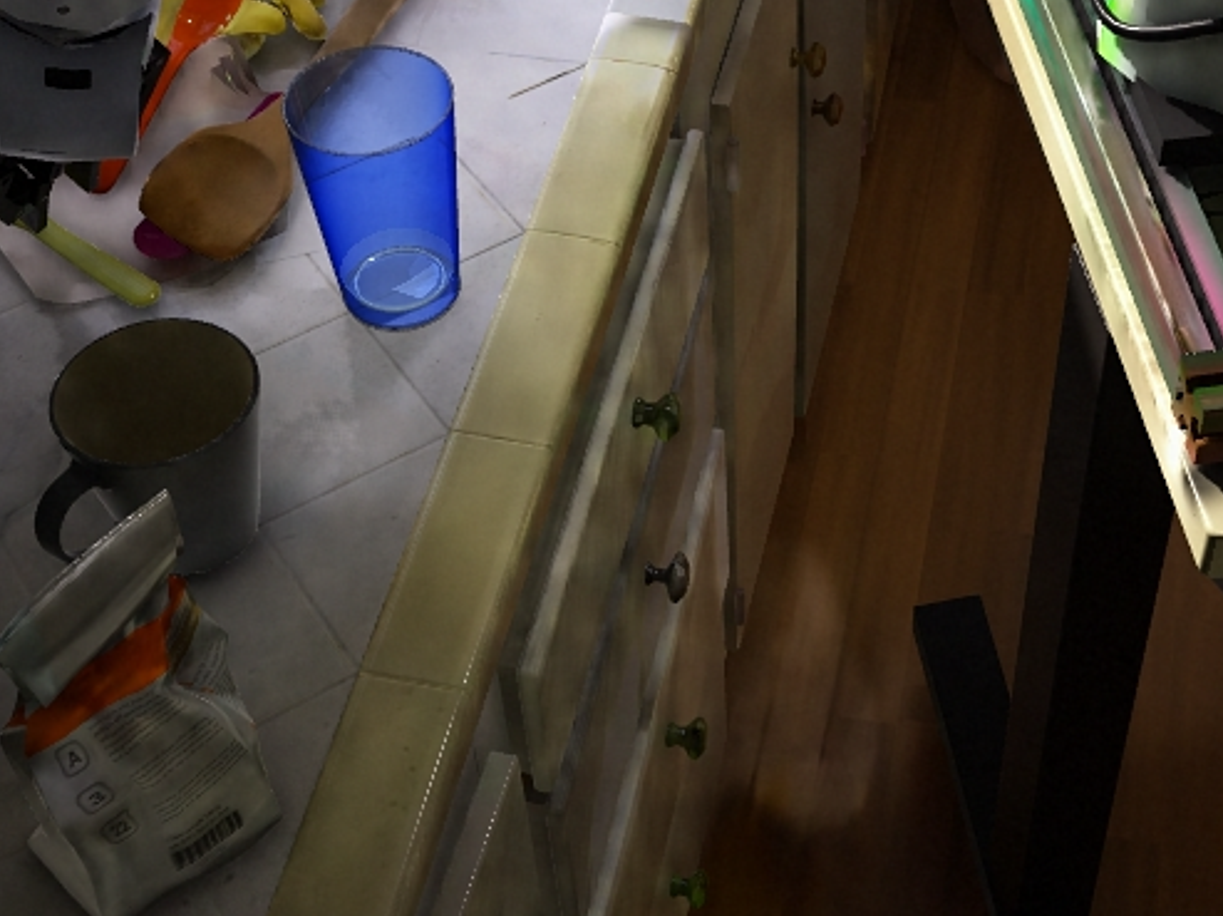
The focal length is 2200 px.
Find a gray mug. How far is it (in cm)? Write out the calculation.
Location: (164, 405)
Edges: (55, 436), (260, 451)
Size in pixels = √((260 − 55)² + (451 − 436)²) = 206 px
True size ≈ 9.3 cm
Depth = focal length × true size ÷ size in pixels = 2200 × 9.3 ÷ 206 = 99.3 cm
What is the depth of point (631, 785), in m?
1.463
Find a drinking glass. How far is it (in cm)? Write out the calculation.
Location: (343, 120)
Edges: (350, 47), (438, 317)
Size in pixels = √((438 − 350)² + (317 − 47)²) = 284 px
True size ≈ 15.0 cm
Depth = focal length × true size ÷ size in pixels = 2200 × 15.0 ÷ 284 = 116.2 cm
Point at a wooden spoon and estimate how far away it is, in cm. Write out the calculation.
Location: (212, 214)
Edges: (193, 133), (277, 216)
Size in pixels = √((277 − 193)² + (216 − 133)²) = 118 px
True size ≈ 6.8 cm
Depth = focal length × true size ÷ size in pixels = 2200 × 6.8 ÷ 118 = 126.8 cm
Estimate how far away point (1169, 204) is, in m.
1.107
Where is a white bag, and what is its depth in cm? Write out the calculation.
Location: (93, 736)
Edges: (5, 754), (235, 684)
Size in pixels = √((235 − 5)² + (754 − 684)²) = 240 px
True size ≈ 10.0 cm
Depth = focal length × true size ÷ size in pixels = 2200 × 10.0 ÷ 240 = 91.7 cm
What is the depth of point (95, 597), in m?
0.870
